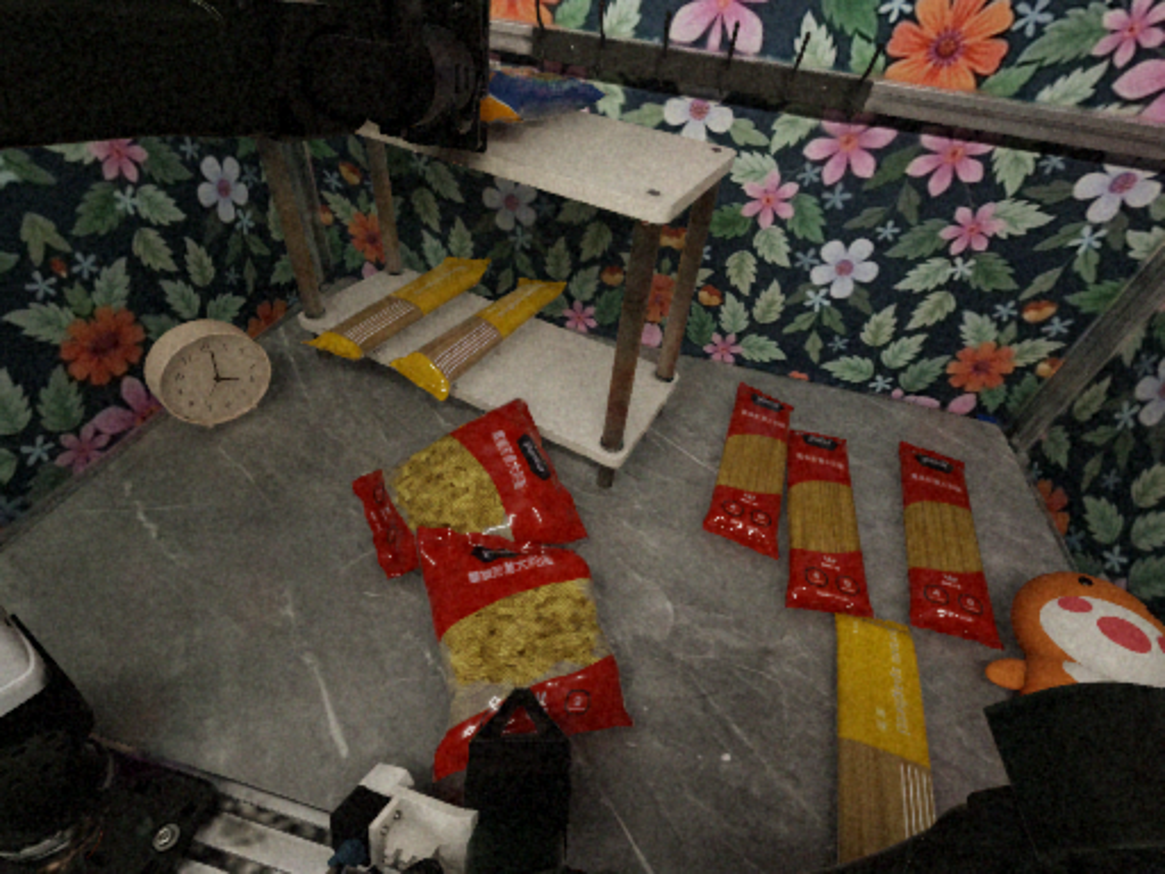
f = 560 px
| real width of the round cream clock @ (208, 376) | 13 cm |
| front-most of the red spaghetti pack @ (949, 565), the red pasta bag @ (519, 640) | The red pasta bag |
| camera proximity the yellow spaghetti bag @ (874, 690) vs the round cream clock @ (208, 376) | The yellow spaghetti bag |
